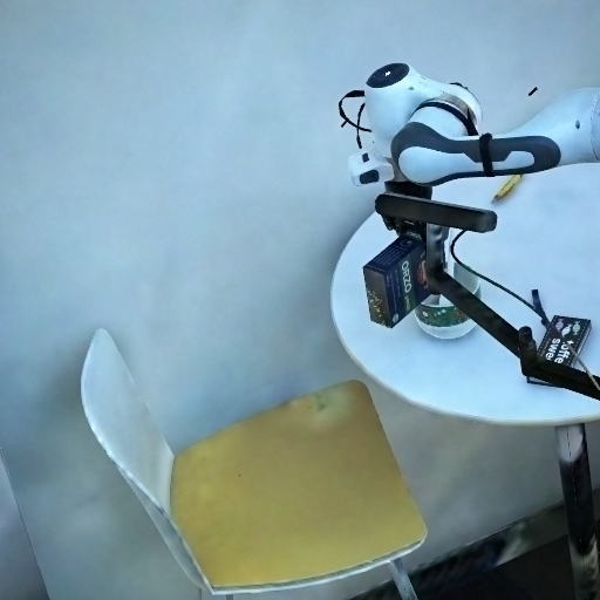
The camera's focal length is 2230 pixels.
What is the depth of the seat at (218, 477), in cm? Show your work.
True size ~ 55.5 cm
Edges: (107, 455), (423, 519)
Apparent size = sqrt((423 - 107)**2 + (519 - 455)**2) = 322 px
Depth = focal length * true size / apparent size = 2230 * 55.5 / 322 = 384.4 cm
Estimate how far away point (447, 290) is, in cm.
322.2
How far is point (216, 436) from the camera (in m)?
4.120
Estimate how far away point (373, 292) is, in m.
3.574
